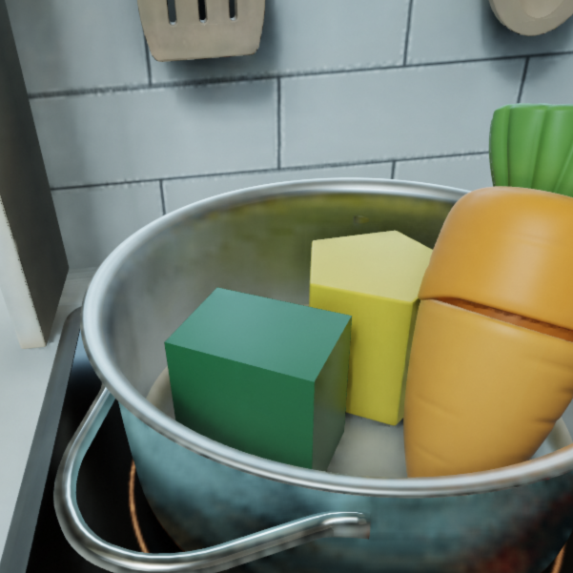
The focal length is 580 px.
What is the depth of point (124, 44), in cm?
21.3
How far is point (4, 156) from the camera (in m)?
0.184
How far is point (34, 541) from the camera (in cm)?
13.8
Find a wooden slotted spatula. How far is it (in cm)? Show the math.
Location: (174, 35)
Edge pixels: (137, 0), (264, 0)
Apparent span = 264 − 137 = 127 px
Actual span ≈ 4.1 cm
Distance from the camera = focal length × actual span / apparent span = 580 × 4.1 / 127 = 18.7 cm
